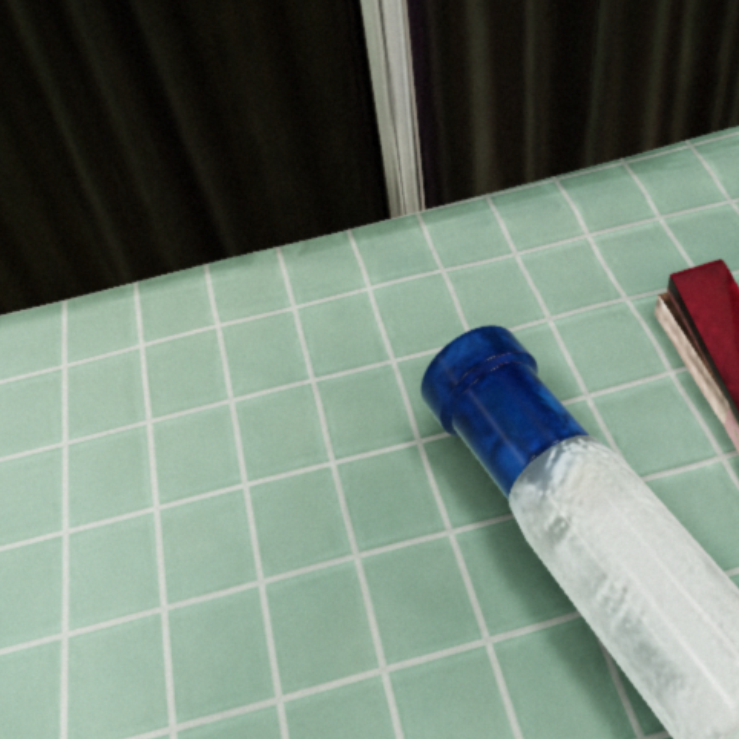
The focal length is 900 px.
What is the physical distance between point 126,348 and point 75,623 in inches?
5.41

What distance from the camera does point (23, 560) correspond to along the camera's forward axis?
373mm

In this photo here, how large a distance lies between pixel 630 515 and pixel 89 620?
0.208 m

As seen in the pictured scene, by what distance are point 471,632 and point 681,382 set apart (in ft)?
0.478

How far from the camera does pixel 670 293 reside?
400 mm

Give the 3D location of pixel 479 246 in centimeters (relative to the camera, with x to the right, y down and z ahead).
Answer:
(5.6, -6.3, 45.3)

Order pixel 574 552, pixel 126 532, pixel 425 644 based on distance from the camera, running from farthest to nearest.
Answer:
pixel 126 532
pixel 425 644
pixel 574 552

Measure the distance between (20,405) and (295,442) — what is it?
0.135 meters

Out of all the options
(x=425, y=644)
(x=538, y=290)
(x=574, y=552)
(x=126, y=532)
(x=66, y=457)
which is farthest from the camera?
(x=538, y=290)

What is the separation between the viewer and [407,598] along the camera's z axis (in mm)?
343

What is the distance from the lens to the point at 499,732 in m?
0.308

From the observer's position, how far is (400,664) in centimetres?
32.7

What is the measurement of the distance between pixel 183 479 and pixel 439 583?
12.0 centimetres

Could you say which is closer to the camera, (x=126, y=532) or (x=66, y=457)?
(x=126, y=532)

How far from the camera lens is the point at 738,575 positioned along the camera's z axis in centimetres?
33.3

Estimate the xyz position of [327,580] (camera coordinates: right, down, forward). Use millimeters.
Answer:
(-16, 81, 352)

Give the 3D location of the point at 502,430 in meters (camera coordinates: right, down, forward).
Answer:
(0.050, 0.023, 0.339)

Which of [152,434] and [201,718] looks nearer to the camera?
[201,718]

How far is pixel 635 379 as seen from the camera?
39.4 cm

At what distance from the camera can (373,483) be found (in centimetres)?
37.7

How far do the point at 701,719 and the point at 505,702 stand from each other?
0.069 meters

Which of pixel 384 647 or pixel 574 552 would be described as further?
pixel 384 647

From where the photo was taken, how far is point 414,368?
1.355 feet
